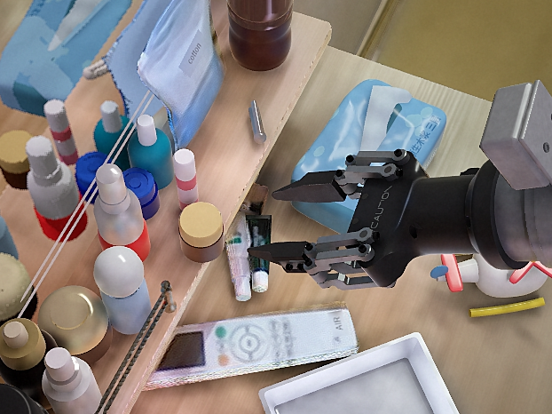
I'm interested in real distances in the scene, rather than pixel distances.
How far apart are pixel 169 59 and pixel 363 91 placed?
24.8 centimetres

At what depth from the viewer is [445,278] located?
84.1 centimetres

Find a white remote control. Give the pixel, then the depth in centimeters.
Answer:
(190, 354), 81.3 centimeters

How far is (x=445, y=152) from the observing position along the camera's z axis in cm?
94.7

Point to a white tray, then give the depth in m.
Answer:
[410,403], 0.812 m

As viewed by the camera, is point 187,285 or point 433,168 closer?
point 187,285

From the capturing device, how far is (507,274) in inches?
32.58

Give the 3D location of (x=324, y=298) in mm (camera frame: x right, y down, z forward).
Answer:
(43, 82, 864)

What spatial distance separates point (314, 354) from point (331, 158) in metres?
0.18

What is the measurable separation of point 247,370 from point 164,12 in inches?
11.96

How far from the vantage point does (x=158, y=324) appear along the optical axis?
2.428ft

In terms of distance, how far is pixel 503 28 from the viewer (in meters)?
1.92

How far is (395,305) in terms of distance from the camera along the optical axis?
86.2 cm

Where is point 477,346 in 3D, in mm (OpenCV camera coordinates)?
(175, 122, 842)

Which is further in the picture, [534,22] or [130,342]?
[534,22]

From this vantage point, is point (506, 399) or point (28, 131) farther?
point (506, 399)

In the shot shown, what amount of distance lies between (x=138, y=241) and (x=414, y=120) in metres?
0.31

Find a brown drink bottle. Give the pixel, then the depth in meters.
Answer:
(249, 37), 0.823 meters

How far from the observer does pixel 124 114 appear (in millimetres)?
744

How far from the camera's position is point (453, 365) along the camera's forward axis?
83.3cm
